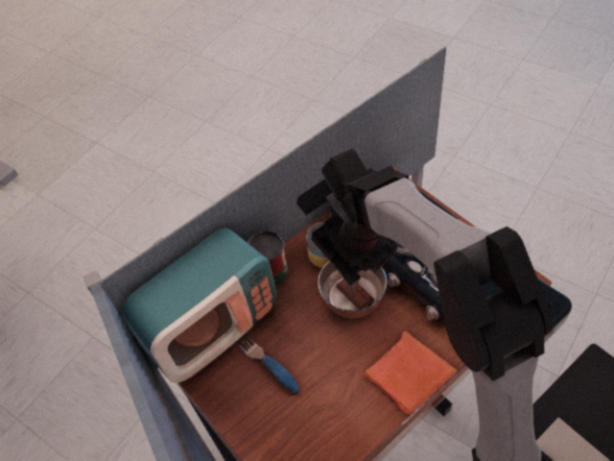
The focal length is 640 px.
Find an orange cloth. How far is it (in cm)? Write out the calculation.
Position in the image: (413, 370)
Endpoints: (387, 352), (433, 393)
Span in pixels = √((433 − 387)² + (393 − 352)²) = 62 px
Physical span ≈ 9.8 cm
Distance = focal length × physical span / span in pixels = 640 × 9.8 / 62 = 101.2 cm
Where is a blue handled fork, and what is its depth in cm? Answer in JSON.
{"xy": [267, 361], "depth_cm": 104.6}
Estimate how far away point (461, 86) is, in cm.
248.8
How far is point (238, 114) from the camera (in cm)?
250.2
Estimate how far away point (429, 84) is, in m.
1.244
